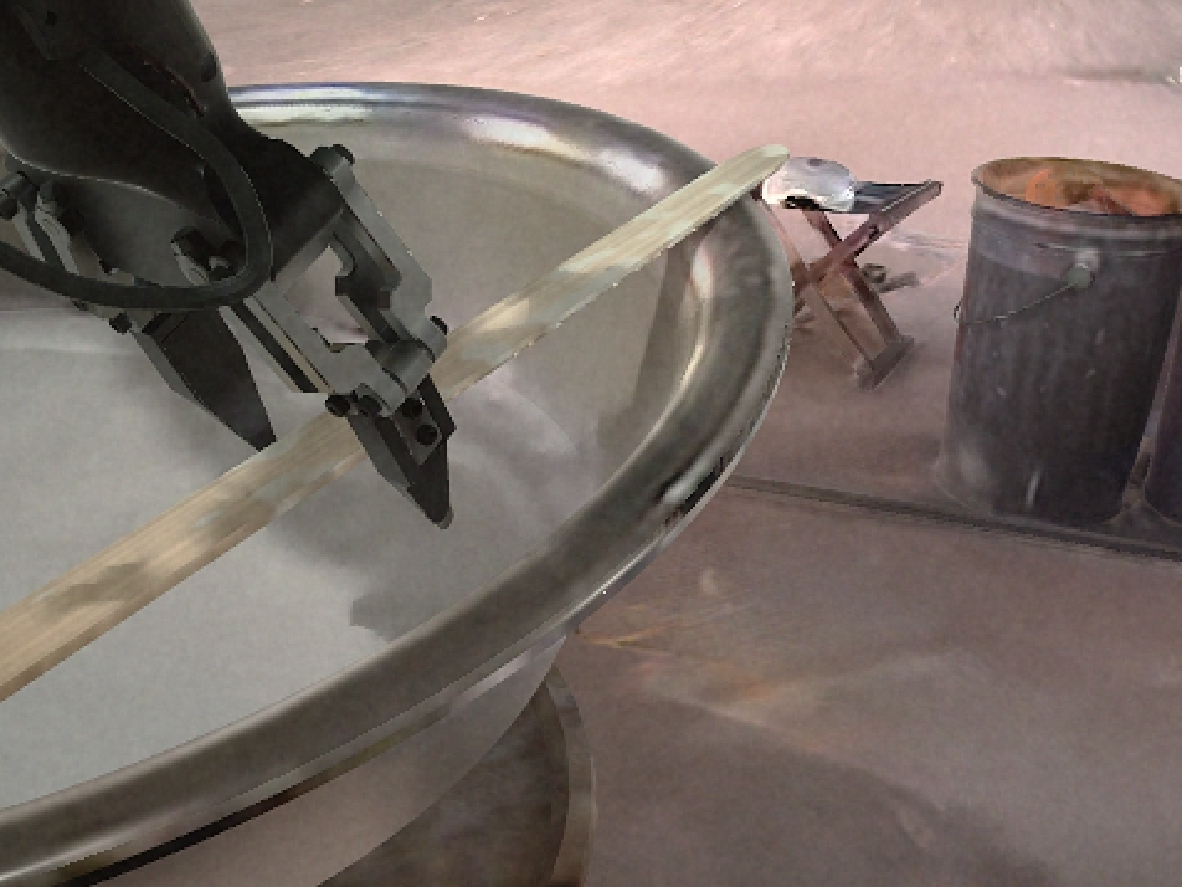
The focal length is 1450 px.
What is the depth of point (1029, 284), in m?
1.89
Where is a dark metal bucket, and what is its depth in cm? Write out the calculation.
Location: (1041, 416)
Opposite edges: (958, 323), (1164, 357)
Apparent span = √((1164 - 958)² + (357 - 323)²) = 209 px
Actual span ≈ 27.3 cm
Distance from the camera = focal length · actual span / apparent span = 1450 · 27.3 / 209 = 189.4 cm
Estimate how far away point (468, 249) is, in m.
0.66
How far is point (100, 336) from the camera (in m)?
0.70
